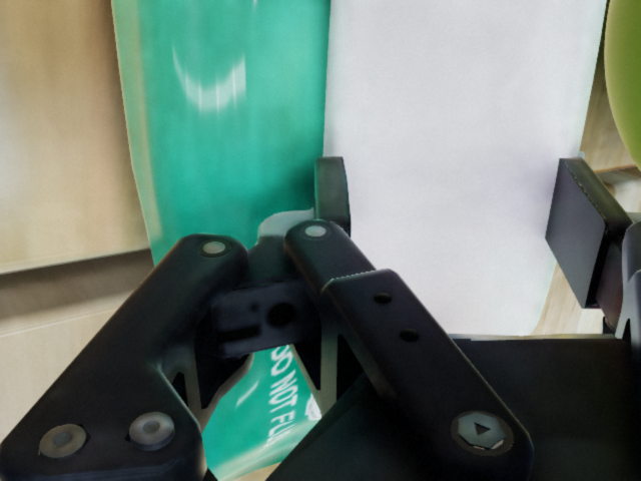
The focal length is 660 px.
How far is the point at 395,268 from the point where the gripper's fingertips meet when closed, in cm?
2.5

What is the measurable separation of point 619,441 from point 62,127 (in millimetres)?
142

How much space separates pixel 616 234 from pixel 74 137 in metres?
0.130

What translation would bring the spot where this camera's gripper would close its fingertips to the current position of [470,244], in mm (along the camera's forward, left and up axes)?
(2, -8, -15)

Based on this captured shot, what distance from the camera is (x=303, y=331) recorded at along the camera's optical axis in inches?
4.99

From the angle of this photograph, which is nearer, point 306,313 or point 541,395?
point 541,395

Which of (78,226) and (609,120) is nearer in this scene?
(78,226)

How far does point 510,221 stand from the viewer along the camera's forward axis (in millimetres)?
170

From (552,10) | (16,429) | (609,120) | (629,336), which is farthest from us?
(609,120)

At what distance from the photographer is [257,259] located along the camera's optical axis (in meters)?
0.126

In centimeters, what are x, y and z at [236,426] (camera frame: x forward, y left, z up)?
(18.8, 2.4, -5.3)

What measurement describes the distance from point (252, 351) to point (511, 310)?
3.39 inches

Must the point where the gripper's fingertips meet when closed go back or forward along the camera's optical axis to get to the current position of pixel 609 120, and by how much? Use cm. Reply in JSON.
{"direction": "forward", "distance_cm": 13.1}

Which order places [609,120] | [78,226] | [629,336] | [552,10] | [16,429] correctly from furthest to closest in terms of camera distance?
[609,120]
[78,226]
[552,10]
[629,336]
[16,429]

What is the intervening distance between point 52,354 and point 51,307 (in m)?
0.014

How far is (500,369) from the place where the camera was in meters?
0.094

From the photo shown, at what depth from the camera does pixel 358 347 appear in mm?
93

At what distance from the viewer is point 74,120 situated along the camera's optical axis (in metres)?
0.167

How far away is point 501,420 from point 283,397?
4.80 inches

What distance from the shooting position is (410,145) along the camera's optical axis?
161 millimetres

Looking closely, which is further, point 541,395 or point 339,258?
point 339,258

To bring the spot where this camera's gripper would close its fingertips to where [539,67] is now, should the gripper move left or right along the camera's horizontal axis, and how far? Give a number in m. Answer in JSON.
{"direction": "right", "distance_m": 0.018}

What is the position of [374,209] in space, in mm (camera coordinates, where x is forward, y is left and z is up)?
(170, -14, 8)

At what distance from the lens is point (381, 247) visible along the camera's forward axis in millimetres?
175

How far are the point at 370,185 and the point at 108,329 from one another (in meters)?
0.086

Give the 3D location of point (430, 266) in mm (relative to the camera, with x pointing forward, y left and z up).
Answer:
(177, -29, -7)

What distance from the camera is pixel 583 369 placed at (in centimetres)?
9.4
